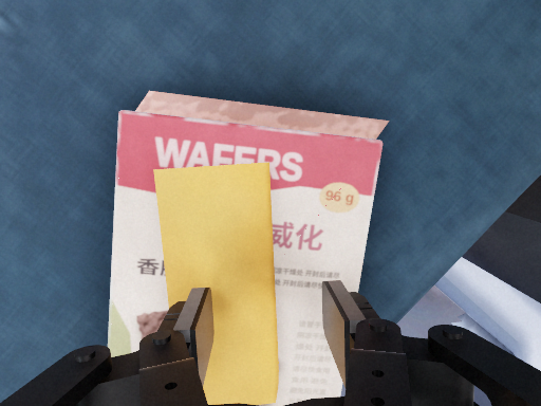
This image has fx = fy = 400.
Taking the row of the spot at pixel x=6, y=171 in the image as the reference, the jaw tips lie below it.
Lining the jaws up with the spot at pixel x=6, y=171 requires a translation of 11.6 cm left and 5.0 cm up.
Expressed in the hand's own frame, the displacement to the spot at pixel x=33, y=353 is 11.3 cm left, 3.9 cm down and 4.2 cm forward.
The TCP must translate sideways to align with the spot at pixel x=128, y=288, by 5.6 cm left.
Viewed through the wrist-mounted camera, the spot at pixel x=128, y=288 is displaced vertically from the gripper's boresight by 0.6 cm up.
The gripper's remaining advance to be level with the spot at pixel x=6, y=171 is 4.1 cm.
